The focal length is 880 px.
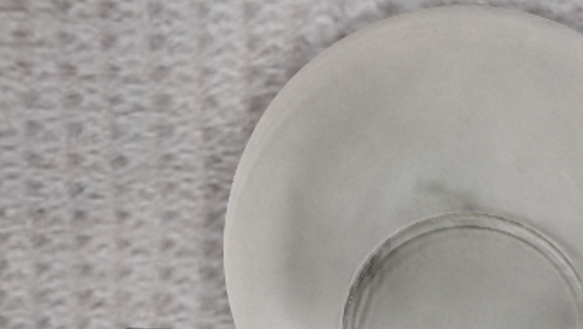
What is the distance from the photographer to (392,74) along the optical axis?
0.603 feet

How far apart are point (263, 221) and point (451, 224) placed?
44 mm

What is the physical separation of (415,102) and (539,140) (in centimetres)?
2.6

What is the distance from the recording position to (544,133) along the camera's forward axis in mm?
170

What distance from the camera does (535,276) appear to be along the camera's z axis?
16.5 centimetres

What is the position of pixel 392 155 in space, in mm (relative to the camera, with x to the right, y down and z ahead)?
(20, -2, 173)

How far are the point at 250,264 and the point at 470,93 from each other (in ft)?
0.20

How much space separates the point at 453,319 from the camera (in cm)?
17.0

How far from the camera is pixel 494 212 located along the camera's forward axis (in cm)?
16.5

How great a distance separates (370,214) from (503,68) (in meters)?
0.04

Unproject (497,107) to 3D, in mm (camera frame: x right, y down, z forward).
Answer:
(41, -11, 173)

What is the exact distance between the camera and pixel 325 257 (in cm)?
17.6

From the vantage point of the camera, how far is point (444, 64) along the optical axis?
0.18 meters

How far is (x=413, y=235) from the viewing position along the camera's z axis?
16.6cm

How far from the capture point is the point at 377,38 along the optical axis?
19.9cm

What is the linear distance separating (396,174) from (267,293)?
0.04m

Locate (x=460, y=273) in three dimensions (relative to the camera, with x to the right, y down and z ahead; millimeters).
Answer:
(33, 21, 168)

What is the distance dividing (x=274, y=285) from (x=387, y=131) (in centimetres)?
4.1
